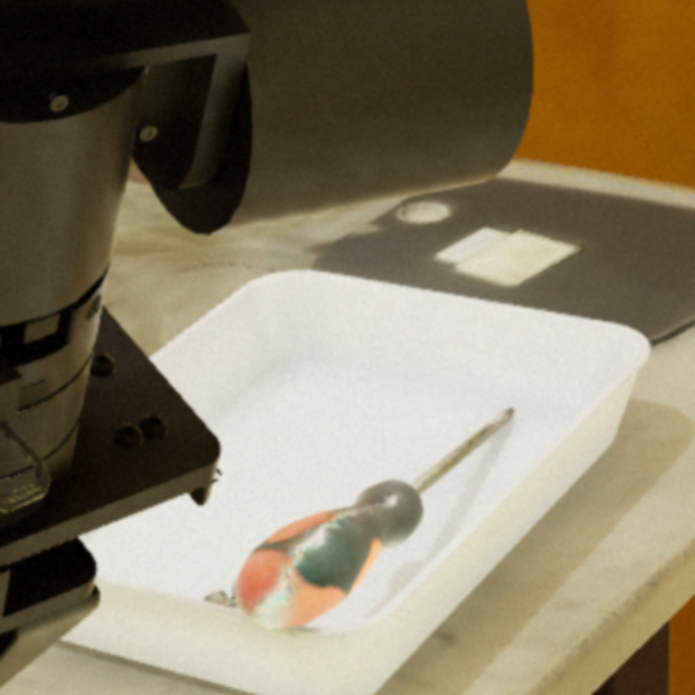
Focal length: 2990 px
> the camera and point (x=152, y=98) more than 40 centimeters apart?
A) No
B) Yes
B
> I'm trying to tell which is farther from the camera, point (x=284, y=188) or point (x=272, y=456).
A) point (x=272, y=456)
B) point (x=284, y=188)
A
> Estimate the camera's range to point (x=586, y=424).
A) 94.7 centimeters
B) 137.2 centimeters
A
> Estimate depth: point (x=596, y=454).
A) 97.5 centimeters
B) 470.2 centimeters
C) 164.8 centimeters
D) 278.3 centimeters
A
> How long would a straight line from point (x=586, y=424) to point (x=4, y=4) be?
A) 93.2 centimeters
B) 46.7 centimeters
B
> Identify the one closer to the camera: point (x=4, y=4) or point (x=688, y=318).
A) point (x=688, y=318)
B) point (x=4, y=4)
B
> Taking depth into account, what's the distance between point (x=596, y=454) and point (x=272, y=456)?
A) 7.2 centimeters
B) 10.7 centimeters
C) 15.9 centimeters
D) 4.8 centimeters
B
> In three-dimensional space, how far apart are point (x=688, y=318) and point (x=284, y=188)?
A) 55.0 centimeters
B) 89.1 centimeters
A
